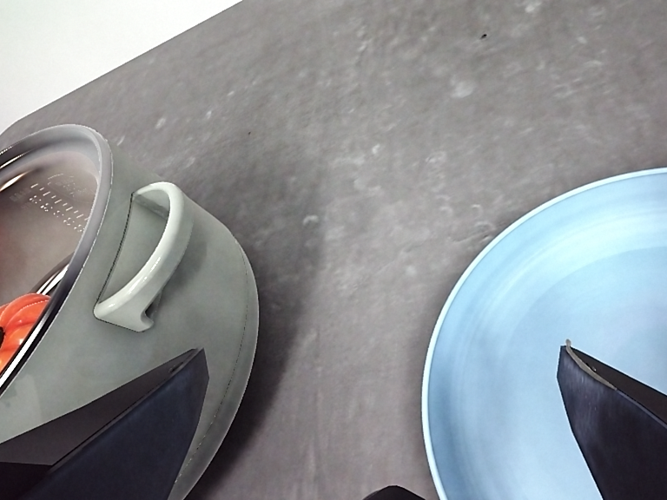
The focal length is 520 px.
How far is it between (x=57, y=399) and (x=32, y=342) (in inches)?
1.03

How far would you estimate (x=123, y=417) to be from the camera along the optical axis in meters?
0.097

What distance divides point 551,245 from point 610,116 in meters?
0.097

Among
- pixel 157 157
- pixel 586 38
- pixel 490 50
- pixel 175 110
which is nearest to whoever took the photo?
pixel 586 38

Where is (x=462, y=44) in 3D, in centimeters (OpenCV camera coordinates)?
(10.0, -15.9, 39.3)

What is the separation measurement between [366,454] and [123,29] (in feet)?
2.272

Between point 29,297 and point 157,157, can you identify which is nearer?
point 29,297

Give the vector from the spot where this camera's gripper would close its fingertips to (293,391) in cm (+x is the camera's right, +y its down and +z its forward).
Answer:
(-3.5, 5.2, 16.6)

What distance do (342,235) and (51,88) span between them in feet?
2.244

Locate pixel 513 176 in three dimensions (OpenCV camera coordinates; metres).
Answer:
(0.108, -0.044, 0.300)

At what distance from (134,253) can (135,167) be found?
0.210 feet

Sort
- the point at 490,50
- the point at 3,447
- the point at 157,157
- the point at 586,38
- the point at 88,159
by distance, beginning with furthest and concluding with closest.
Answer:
the point at 157,157 → the point at 490,50 → the point at 586,38 → the point at 88,159 → the point at 3,447

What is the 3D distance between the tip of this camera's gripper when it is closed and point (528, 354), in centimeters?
12.9

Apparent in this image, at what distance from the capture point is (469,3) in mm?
418

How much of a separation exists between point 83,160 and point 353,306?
0.177 metres

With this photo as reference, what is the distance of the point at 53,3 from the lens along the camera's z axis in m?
0.708

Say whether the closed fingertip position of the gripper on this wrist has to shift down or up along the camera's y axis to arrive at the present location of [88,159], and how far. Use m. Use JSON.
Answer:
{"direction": "up", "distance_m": 0.081}

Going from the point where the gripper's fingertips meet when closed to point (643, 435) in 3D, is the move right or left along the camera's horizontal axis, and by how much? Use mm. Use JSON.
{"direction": "right", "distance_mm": 44}

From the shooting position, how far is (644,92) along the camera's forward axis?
283mm

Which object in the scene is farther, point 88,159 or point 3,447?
point 88,159

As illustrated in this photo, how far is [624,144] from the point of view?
0.892 feet

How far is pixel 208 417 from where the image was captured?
0.268 m

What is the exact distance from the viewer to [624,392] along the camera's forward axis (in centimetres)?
9.9

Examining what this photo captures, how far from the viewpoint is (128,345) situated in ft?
0.775

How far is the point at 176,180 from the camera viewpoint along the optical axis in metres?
0.506

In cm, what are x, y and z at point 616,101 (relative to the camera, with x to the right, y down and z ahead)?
(16.6, -8.7, 29.0)

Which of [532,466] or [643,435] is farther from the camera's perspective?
[532,466]
